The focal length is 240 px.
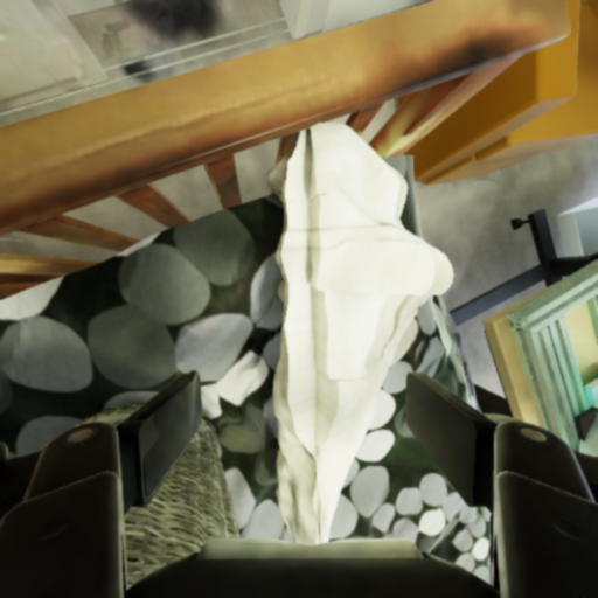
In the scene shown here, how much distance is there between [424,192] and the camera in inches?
48.54

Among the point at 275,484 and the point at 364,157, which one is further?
the point at 275,484

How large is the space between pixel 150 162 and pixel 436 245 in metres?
1.37

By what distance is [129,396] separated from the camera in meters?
0.30

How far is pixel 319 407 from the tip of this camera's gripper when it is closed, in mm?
153

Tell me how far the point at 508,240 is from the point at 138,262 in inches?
68.65

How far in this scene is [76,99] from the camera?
937mm

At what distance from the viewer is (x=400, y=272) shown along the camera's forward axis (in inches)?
7.50

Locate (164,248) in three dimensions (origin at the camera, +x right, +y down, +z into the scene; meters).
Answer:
(-0.147, -0.055, 0.265)

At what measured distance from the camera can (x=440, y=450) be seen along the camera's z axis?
7.3 cm

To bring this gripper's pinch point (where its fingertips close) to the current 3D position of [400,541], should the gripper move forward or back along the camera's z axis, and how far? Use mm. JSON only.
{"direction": "back", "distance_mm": 74}

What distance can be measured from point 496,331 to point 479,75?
0.41 metres

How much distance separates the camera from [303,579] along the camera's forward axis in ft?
0.09

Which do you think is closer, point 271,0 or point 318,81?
point 318,81

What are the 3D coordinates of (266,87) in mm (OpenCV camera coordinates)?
(-27, -176, 203)

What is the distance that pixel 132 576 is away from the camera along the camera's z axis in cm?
12.4

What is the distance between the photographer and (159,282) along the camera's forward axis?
26.4 centimetres

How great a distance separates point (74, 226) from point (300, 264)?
27.1 cm

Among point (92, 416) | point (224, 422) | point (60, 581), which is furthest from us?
point (224, 422)

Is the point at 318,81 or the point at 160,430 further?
the point at 318,81

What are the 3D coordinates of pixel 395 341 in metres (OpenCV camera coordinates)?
(0.109, 0.048, 0.275)

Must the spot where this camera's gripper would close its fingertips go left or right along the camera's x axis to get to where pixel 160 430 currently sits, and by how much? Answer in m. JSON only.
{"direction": "left", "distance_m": 0.040}

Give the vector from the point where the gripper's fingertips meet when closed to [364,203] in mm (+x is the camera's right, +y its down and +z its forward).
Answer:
(58, -124, 111)

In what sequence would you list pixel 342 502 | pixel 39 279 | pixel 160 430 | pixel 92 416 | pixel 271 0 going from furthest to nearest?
pixel 271 0 > pixel 39 279 > pixel 342 502 > pixel 92 416 > pixel 160 430

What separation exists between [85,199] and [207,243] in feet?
0.34

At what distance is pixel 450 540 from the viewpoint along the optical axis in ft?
1.55

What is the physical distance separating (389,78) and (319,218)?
14.6 centimetres
